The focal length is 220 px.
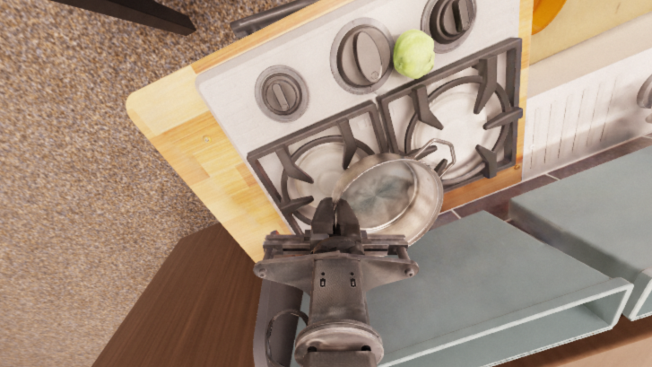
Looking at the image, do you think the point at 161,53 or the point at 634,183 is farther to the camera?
the point at 161,53

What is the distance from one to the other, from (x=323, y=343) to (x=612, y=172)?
0.332 m

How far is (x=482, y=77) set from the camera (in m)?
0.199

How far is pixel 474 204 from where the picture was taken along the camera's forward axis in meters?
0.293

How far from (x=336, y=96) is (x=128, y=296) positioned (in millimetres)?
1401

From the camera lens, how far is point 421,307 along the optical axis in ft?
0.575

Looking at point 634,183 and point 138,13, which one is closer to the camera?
point 634,183

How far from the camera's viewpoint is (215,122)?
0.721ft

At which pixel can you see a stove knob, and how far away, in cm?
[285, 96], 18.7 cm

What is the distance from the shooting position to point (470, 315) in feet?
0.507

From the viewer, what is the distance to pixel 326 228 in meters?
0.147

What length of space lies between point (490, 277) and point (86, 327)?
5.766 ft

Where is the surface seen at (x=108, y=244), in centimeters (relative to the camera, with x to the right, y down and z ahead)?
(-87.3, 24.8, 90.0)

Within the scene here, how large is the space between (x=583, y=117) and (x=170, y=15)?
2.480ft

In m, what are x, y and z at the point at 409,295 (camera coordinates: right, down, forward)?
(0.074, 0.099, 0.189)

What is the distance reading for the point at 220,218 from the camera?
27.2 cm

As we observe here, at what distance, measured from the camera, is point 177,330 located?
51.4 centimetres

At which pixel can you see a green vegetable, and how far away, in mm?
(412, 46), 166 mm

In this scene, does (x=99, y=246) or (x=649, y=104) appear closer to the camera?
(x=649, y=104)
